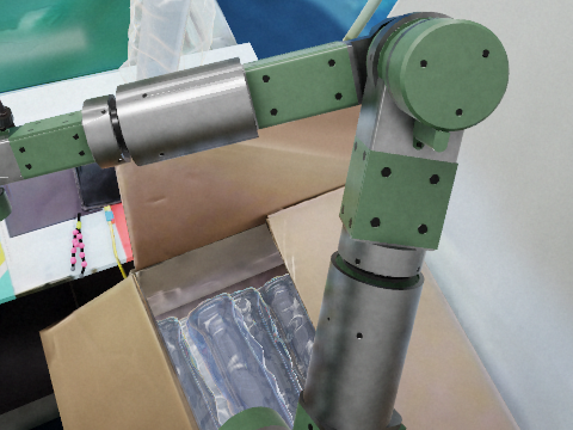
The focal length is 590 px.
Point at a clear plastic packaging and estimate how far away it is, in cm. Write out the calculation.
Pixel: (228, 358)
Endpoints: (213, 383), (263, 357)
Size in the image = √((263 − 213)² + (383 − 357)²) = 56 px
Physical size ≈ 8.5 cm
Distance = focal length × physical size / size in the image = 590 × 8.5 / 56 = 89.6 cm
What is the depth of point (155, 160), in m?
0.415
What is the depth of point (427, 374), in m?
0.765
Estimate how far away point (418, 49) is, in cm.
32.4
